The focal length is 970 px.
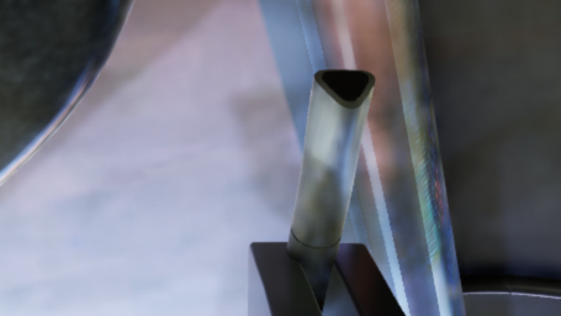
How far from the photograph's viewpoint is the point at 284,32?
0.15 m

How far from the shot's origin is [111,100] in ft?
0.55

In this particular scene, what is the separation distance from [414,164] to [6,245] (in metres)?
0.09

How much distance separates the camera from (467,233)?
274 mm

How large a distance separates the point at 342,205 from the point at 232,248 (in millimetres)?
53

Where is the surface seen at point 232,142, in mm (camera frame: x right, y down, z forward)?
(-9, -3, 174)

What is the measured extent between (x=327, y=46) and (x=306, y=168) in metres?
0.02

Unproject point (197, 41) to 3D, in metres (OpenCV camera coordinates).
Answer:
(-0.013, -0.019, 0.156)

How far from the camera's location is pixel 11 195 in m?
0.19

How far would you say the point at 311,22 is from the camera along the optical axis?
154mm

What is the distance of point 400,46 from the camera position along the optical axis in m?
0.16

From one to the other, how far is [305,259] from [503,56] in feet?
0.30

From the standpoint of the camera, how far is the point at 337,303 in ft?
0.52

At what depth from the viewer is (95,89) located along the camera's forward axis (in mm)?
165

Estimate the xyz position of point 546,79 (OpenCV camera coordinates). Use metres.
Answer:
(0.061, -0.018, 0.230)

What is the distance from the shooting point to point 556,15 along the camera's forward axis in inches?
8.50
